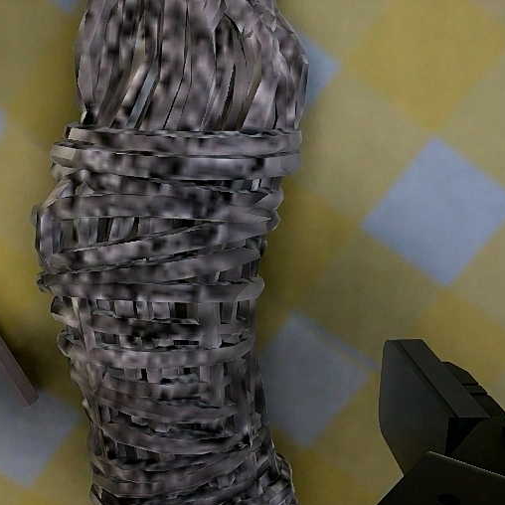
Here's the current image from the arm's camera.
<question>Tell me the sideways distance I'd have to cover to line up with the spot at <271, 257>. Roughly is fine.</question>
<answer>1 in right</answer>
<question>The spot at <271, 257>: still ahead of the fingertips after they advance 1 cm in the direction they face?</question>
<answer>yes</answer>
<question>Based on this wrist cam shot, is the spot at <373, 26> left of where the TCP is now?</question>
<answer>no</answer>
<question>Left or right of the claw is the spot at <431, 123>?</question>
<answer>right</answer>
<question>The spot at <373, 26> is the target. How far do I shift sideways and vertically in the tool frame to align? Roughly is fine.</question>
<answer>2 in right and 3 in up</answer>
